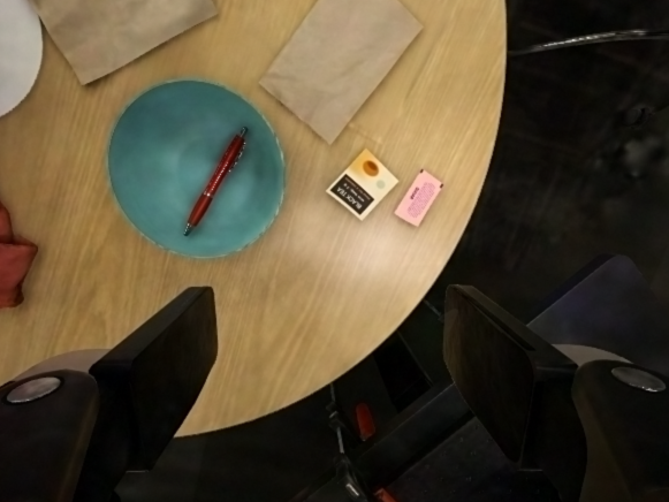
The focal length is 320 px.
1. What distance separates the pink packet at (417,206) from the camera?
39.9 centimeters or so.
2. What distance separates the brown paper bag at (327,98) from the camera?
37.2 centimeters or so.
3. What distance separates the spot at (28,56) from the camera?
33.9 centimeters or so.
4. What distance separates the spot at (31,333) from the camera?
39.2 centimeters or so.
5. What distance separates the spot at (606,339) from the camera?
39.0 centimeters or so.
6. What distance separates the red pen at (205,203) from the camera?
35.2 centimeters or so.
